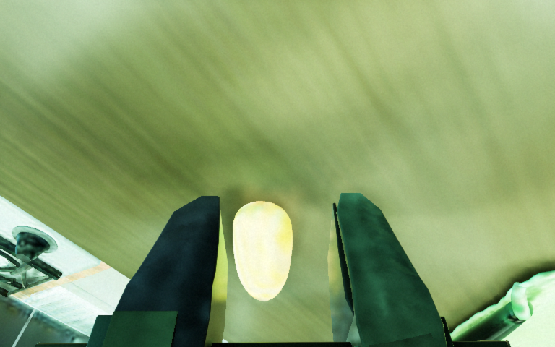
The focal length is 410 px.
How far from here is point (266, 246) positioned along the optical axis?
0.396ft

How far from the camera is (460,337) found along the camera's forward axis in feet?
0.538

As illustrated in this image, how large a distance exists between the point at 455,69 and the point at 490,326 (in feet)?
0.343

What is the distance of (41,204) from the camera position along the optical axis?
153 millimetres

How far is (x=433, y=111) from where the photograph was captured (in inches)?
3.92

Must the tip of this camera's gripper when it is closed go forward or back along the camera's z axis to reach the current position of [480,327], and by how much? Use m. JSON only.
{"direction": "forward", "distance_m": 0.038}

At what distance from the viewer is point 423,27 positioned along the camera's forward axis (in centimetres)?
8.5

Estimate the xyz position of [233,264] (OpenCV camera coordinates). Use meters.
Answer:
(-0.017, 0.036, 0.164)

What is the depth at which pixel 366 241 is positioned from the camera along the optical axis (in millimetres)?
94

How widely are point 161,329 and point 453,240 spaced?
0.097 meters

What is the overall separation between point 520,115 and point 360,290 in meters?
0.057

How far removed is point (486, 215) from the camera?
0.402 feet

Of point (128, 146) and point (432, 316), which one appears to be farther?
point (128, 146)

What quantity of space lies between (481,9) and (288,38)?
3.9cm

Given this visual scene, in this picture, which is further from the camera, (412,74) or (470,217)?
(470,217)

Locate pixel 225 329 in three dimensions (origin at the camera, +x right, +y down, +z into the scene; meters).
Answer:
(-0.027, 0.080, 0.210)

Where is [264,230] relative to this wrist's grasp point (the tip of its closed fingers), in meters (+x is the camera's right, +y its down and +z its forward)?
(-0.003, 0.004, 0.004)

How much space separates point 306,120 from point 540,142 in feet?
0.190

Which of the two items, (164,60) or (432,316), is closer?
(432,316)

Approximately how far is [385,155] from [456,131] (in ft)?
0.061

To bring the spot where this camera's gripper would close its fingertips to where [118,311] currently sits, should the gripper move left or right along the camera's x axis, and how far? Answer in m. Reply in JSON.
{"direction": "left", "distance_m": 0.030}

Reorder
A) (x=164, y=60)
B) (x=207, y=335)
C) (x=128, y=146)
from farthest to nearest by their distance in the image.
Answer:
1. (x=128, y=146)
2. (x=164, y=60)
3. (x=207, y=335)

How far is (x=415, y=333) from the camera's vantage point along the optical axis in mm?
77

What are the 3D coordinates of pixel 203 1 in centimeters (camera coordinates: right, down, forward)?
(-1.6, -3.7, 8.8)

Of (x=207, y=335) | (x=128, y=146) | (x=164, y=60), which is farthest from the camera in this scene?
(x=128, y=146)

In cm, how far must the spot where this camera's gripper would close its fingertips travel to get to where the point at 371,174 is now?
3.0

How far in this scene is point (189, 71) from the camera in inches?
3.99
